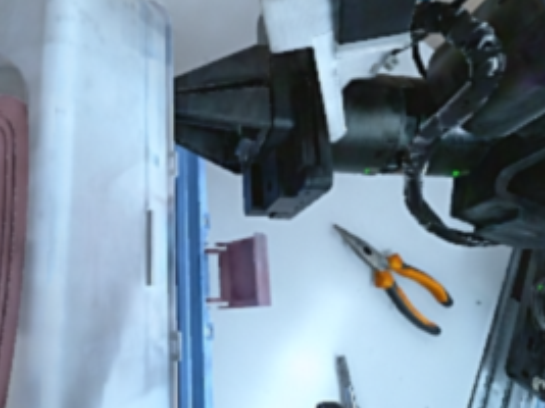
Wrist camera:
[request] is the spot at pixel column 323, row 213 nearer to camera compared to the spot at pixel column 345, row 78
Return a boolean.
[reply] false
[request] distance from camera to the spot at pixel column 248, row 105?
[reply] about 18.6 centimetres
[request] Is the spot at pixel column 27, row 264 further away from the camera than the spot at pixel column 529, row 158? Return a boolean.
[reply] false
